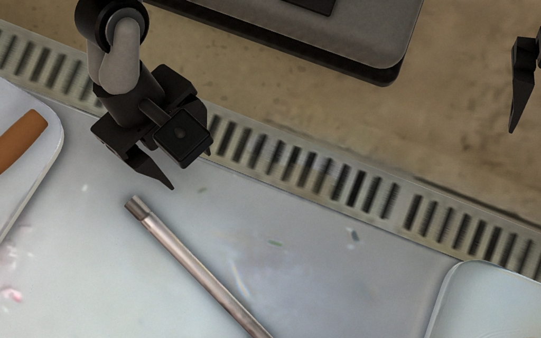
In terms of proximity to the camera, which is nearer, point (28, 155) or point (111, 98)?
point (111, 98)

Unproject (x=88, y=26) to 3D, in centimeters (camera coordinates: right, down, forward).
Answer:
(-17.2, -13.5, 126.6)

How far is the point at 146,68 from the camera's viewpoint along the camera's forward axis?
1317 mm

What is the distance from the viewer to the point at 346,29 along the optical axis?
219.5 centimetres

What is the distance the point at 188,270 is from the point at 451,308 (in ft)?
0.93

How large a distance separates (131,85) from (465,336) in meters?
0.45

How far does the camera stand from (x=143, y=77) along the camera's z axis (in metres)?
1.30

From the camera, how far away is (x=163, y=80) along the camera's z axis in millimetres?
1356

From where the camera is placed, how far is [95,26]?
1.25m

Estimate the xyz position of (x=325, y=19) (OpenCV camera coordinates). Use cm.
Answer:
(9.0, -24.4, 219.5)

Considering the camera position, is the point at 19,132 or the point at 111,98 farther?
the point at 19,132

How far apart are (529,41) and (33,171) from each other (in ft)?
1.74

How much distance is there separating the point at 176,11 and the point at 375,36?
0.35 m

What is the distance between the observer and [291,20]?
2.20 metres

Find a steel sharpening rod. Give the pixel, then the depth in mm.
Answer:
[231, 304], 1422 mm

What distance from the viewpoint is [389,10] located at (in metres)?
2.20

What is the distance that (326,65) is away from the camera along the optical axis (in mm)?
2302

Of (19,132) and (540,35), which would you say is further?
(19,132)
